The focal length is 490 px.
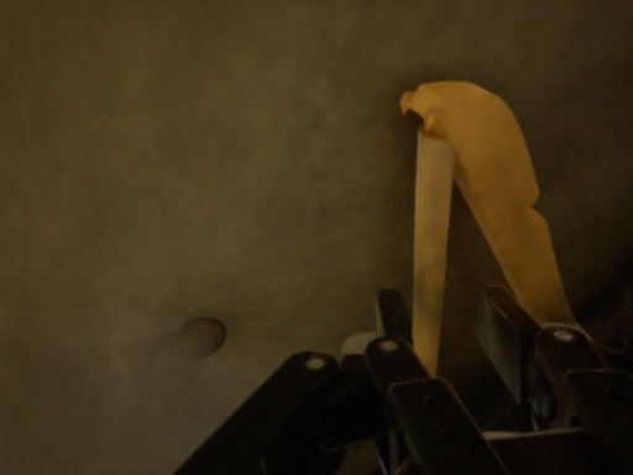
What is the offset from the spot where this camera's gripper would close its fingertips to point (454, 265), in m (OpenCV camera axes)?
(0.018, -0.014, 0.041)

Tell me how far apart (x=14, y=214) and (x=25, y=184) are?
0.045ft

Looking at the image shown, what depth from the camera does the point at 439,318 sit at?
17.5cm

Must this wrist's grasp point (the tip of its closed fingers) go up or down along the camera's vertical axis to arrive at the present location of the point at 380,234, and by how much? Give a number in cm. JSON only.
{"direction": "up", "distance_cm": 2.7}

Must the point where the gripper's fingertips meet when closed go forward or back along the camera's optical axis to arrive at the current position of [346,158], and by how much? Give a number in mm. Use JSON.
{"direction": "back", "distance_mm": 23}

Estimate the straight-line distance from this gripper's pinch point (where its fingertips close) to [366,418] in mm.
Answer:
60

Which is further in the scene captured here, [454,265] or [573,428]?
[454,265]

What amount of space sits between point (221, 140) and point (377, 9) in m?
0.054

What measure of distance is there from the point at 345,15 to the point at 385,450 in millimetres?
108

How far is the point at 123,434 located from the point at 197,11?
0.523 feet

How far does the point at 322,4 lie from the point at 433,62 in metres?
0.036

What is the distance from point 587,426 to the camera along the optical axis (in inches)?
3.39

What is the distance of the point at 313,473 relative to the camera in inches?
4.45

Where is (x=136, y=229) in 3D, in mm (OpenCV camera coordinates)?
(-57, -3, 156)

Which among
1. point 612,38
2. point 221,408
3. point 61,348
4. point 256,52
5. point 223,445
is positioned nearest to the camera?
point 223,445

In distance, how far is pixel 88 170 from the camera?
152 mm

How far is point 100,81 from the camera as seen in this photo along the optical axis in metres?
0.140

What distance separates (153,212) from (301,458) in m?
0.084

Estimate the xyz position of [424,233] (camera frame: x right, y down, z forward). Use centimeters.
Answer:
(3.3, -0.1, 14.8)

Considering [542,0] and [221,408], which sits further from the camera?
[221,408]

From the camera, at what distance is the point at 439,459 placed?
7.7 centimetres

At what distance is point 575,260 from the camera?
242 mm

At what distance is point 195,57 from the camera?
0.427ft

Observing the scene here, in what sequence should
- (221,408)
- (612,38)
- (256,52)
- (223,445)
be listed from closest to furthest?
(223,445) → (256,52) → (612,38) → (221,408)

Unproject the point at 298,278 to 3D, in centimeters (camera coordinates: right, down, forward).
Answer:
(-0.6, 1.5, 17.3)

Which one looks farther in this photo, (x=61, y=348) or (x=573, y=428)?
(x=61, y=348)

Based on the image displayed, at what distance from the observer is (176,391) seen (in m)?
0.193
